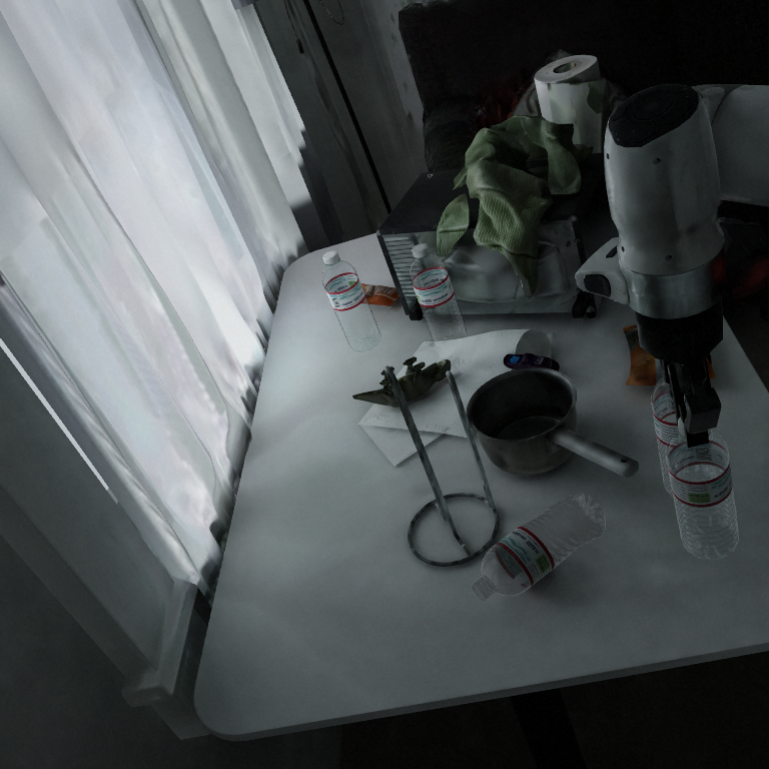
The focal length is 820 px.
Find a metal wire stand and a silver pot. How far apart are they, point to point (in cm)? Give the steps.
Metal wire stand: at (391, 375), depth ≈ 93.8 cm
Silver pot: at (541, 429), depth ≈ 119.4 cm
Gap in the image plane ≈ 23.2 cm
Depth gap = 119.4 - 93.8 = 25.6 cm
Total distance = sqrt(gap in the image plane^2 + depth gap^2) = sqrt(23.2^2 + 25.6^2) = 34.5 cm
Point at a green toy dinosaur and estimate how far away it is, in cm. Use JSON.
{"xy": [416, 378], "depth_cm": 130.6}
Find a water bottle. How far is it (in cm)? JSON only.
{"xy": [704, 529], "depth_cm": 89.8}
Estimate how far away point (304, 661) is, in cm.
101.4
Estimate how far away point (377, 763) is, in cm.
169.2
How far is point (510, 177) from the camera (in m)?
1.288
